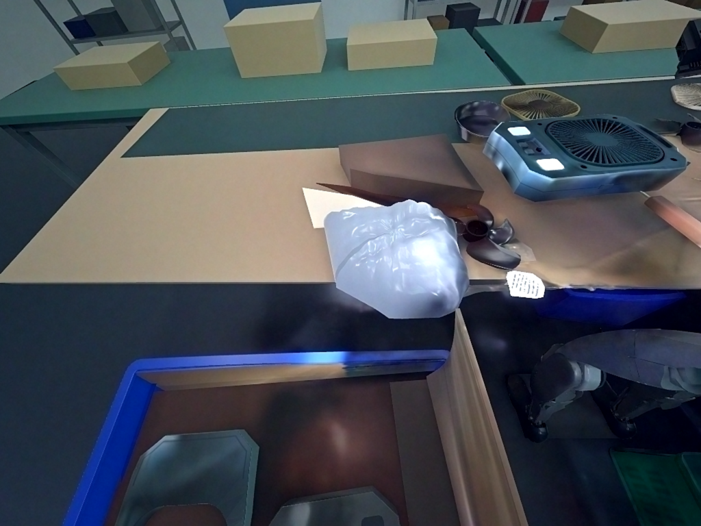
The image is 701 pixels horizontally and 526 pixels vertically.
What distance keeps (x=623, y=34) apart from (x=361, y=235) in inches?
46.68

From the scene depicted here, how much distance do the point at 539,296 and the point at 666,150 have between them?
0.388 meters

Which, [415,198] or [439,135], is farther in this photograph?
[439,135]

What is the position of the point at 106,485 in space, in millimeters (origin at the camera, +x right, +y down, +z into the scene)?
(-409, 372, 414)

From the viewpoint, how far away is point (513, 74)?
0.802 meters

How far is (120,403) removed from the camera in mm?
445

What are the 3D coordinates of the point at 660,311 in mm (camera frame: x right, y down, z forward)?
(1126, 175, 899)

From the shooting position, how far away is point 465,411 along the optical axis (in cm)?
32.6

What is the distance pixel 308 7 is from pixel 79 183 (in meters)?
1.272

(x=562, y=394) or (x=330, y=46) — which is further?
(x=330, y=46)

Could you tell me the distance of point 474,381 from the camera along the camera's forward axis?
0.829ft

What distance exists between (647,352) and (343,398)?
553 mm

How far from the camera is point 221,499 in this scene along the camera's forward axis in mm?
391

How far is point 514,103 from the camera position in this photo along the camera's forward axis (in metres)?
0.652

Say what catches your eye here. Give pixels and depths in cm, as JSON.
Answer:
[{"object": "plastic bag", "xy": [417, 243], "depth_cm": 32.0}, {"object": "fan housing shell", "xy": [220, 455], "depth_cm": 42.4}, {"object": "flat brown box", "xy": [414, 164], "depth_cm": 46.6}, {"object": "blue grey fan", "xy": [558, 161], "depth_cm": 42.8}, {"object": "dark propeller", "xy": [511, 259], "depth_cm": 36.8}]

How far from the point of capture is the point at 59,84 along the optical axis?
103.5cm

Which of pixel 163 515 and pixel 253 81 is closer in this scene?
pixel 163 515

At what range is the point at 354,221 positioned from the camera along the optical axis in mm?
351
